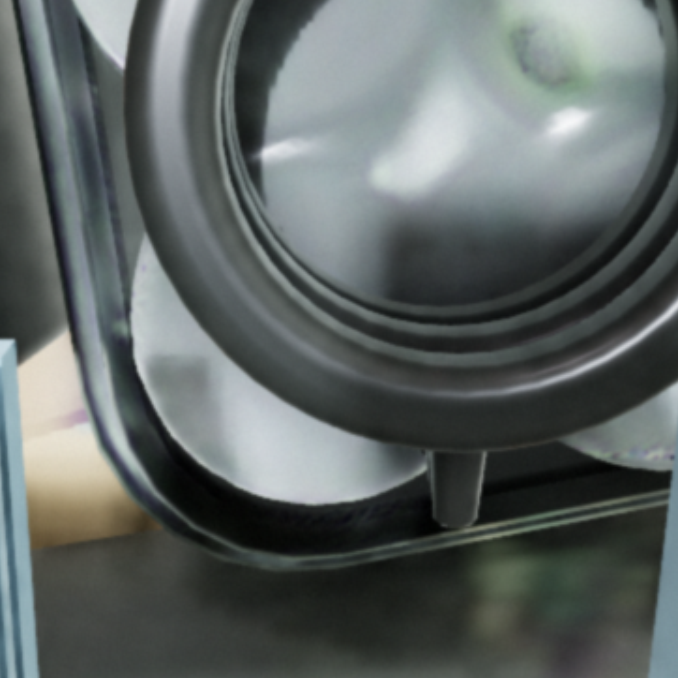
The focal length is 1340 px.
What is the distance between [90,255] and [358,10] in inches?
1.70

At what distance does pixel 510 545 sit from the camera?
0.207 m

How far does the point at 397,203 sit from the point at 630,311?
34 mm

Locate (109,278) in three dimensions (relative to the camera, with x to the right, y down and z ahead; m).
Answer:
(-0.027, -0.007, 0.158)

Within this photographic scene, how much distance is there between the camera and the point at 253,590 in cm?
20.4

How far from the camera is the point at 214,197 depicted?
0.114 meters

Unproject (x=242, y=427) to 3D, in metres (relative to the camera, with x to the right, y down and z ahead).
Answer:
(-0.011, 0.010, 0.148)

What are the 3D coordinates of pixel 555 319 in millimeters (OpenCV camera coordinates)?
(20, -2, 128)

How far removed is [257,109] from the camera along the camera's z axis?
0.141 metres

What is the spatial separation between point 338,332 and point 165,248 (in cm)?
1.7

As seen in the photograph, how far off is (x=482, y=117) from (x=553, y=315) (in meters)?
0.026

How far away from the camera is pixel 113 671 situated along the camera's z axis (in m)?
0.183

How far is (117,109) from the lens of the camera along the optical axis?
170mm

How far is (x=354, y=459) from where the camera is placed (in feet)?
0.488

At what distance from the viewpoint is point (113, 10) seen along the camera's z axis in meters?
0.138

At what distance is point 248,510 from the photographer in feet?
0.540

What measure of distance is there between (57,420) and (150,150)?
13.0 centimetres
